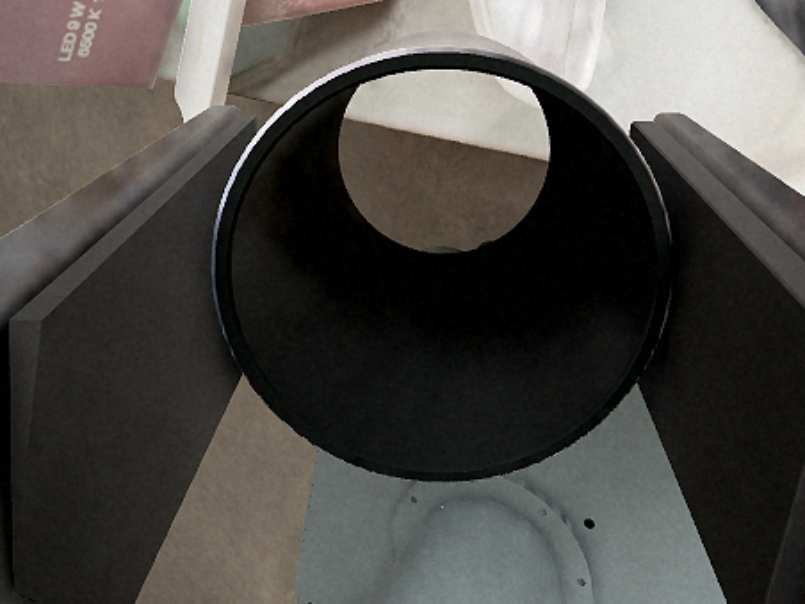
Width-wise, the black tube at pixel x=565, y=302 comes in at 46 millimeters.
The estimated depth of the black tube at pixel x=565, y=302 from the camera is 97 millimeters.
